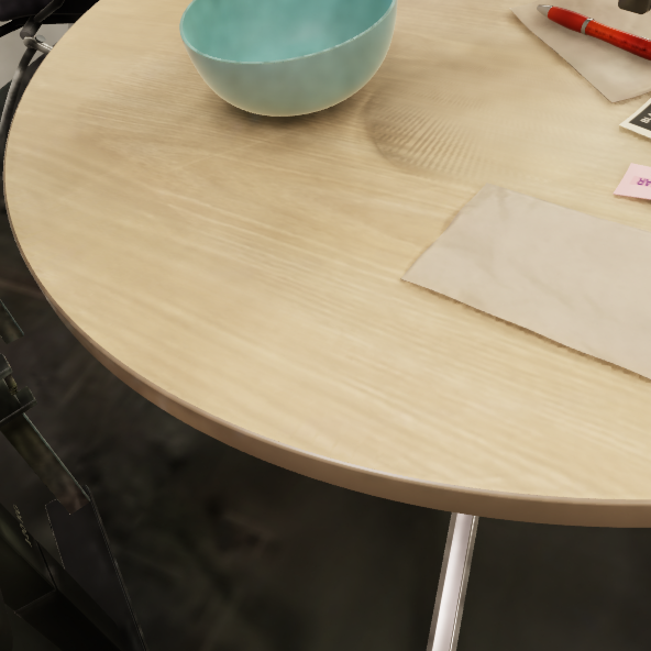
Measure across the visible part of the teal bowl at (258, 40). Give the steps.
True size ≈ 15.6 cm
Edges: (190, 57), (396, 16)
Apparent size = √((396 − 190)² + (57 − 16)²) = 210 px
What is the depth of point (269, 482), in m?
1.200
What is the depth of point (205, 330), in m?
0.442
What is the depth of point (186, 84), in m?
0.640
